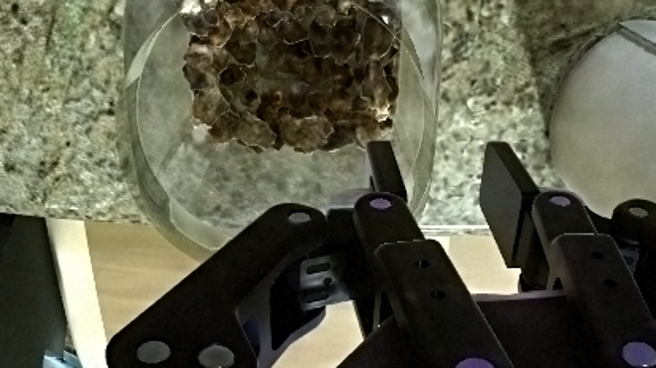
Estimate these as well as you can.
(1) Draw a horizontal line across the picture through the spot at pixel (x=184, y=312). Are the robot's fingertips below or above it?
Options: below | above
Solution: above
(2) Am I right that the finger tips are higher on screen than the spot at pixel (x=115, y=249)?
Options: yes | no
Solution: yes
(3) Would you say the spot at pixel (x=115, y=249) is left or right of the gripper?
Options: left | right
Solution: left
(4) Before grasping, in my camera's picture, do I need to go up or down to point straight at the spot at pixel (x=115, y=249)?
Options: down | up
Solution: down
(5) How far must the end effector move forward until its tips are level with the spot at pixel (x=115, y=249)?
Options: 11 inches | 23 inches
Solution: 11 inches
